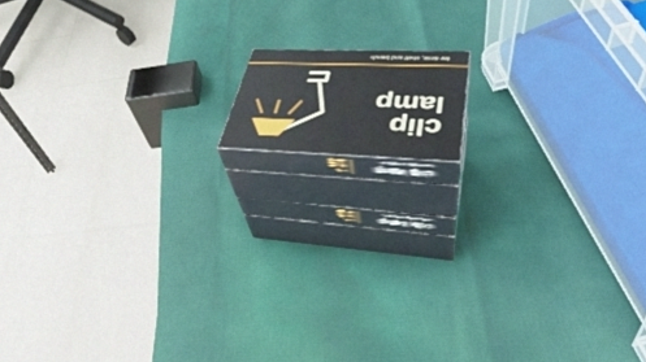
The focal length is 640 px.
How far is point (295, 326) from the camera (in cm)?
42.3
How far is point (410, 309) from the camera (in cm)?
41.4
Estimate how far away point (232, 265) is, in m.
0.461
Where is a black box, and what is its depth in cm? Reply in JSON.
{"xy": [319, 122], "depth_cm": 38.4}
